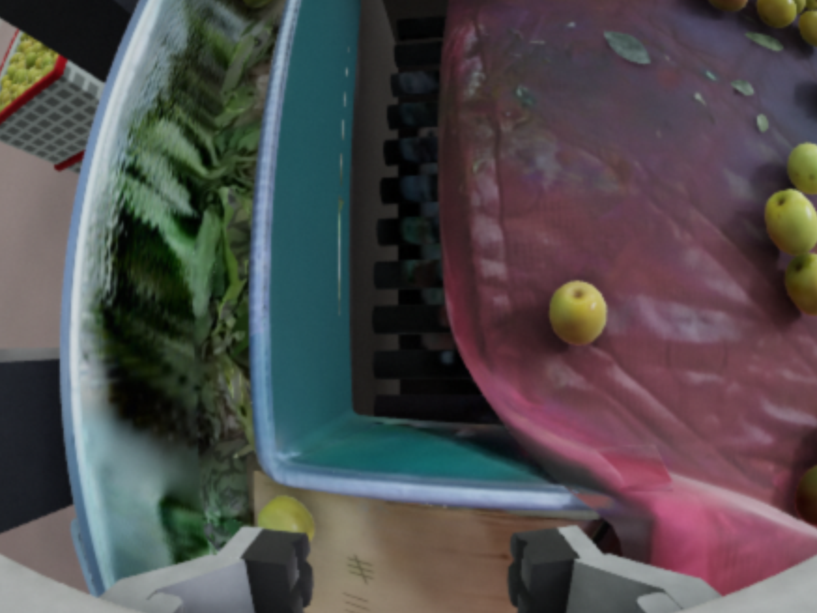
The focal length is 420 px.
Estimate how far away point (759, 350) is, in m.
0.19
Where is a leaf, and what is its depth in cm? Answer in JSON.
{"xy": [236, 58], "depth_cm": 25.0}
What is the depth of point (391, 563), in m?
0.22
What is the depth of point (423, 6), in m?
0.41
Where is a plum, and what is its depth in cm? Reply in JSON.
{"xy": [582, 324], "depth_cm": 17.6}
